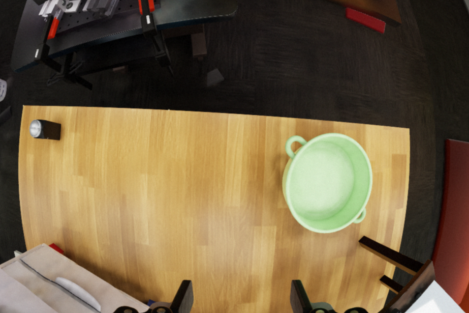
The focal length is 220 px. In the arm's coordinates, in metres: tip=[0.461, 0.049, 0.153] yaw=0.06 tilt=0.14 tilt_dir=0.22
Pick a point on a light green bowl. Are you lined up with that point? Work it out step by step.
Light green bowl: at (334, 198)
Going straight down, the gripper lands at: (225, 211)
Offset right in the picture ≈ 0.189 m
Offset up in the picture ≈ 0.018 m
Picture right, in the arm's axes = (cos(yaw), sin(yaw)) = (cos(0.06), sin(0.06)) = (0.998, 0.060)
Picture up, in the arm's axes = (-sin(yaw), cos(yaw)) = (-0.060, 0.998)
Move = offset right * picture right + offset up * picture up = 0.189 * (0.998, 0.060) + 0.018 * (-0.060, 0.998) = (0.188, 0.029) m
Target = tip + move = (0.461, 0.049) + (0.188, 0.029) = (0.649, 0.078) m
Distance to move = sqrt(0.188^2 + 0.029^2) = 0.190 m
Lined up (within 0.02 m)? 0.190 >= 0.02, so no
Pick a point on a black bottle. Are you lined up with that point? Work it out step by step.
Black bottle: at (42, 130)
Going straight down, the gripper lands at: (225, 211)
Offset right in the picture ≈ -0.332 m
Offset up in the picture ≈ 0.129 m
Picture right, in the arm's axes = (cos(yaw), sin(yaw)) = (cos(0.06), sin(0.06)) = (0.998, 0.060)
Picture up, in the arm's axes = (-sin(yaw), cos(yaw)) = (-0.060, 0.998)
Move = offset right * picture right + offset up * picture up = -0.332 * (0.998, 0.060) + 0.129 * (-0.060, 0.998) = (-0.339, 0.109) m
Target = tip + move = (0.461, 0.049) + (-0.339, 0.109) = (0.122, 0.158) m
Distance to move = sqrt((-0.339)^2 + 0.109^2) = 0.356 m
Lined up (within 0.02 m)? 0.356 >= 0.02, so no
